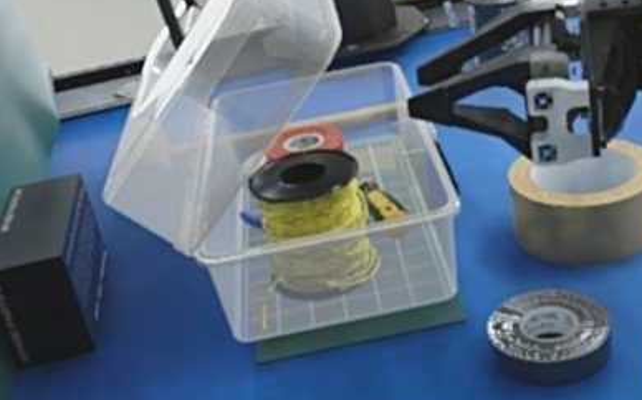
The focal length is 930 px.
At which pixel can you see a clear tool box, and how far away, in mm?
(257, 19), 539 mm

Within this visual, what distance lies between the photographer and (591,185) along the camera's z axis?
0.724 metres

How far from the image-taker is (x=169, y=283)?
2.450ft

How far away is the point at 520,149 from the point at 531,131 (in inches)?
0.54

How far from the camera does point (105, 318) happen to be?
28.31 inches

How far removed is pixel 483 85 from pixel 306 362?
22.9 centimetres

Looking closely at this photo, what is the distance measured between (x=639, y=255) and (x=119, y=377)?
0.373m

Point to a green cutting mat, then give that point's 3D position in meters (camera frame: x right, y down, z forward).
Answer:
[424,321], at (0.071, 0.083, 0.630)

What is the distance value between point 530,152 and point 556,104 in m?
0.047

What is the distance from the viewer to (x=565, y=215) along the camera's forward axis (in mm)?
640

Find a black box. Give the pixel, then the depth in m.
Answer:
(35, 308), 0.658 m

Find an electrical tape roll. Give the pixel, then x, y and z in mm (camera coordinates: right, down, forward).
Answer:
[578, 341], at (155, 85, 551)

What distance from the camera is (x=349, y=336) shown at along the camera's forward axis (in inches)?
24.86

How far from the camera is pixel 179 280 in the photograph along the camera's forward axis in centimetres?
74.8

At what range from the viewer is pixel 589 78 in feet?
1.525

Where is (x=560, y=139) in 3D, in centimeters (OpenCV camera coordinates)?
(12.5, -3.1, 47.6)

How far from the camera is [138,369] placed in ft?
2.135

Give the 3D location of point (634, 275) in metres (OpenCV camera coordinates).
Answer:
(0.218, 0.052, 0.633)
